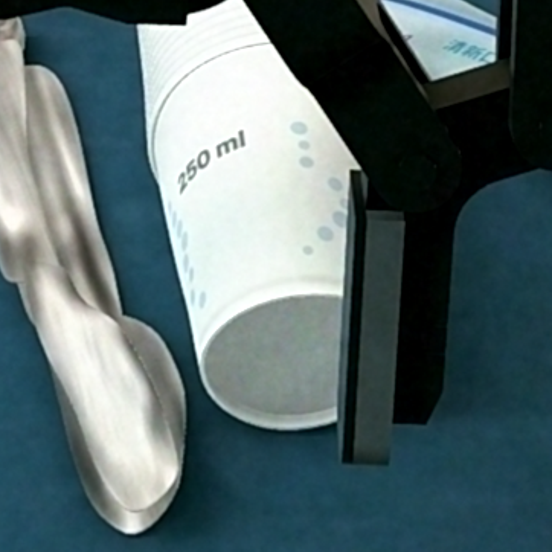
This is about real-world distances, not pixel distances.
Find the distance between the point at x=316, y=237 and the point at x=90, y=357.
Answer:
2.7 inches
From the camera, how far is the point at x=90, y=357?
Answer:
22.7 inches
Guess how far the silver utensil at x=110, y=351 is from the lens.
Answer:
22.8 inches
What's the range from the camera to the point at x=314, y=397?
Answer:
23.1 inches
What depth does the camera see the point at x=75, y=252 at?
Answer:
25.0 inches
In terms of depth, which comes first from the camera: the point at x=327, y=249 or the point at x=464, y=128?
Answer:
The point at x=464, y=128
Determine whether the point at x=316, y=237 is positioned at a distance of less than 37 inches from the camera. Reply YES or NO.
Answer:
YES
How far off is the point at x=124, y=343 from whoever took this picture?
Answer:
22.9 inches
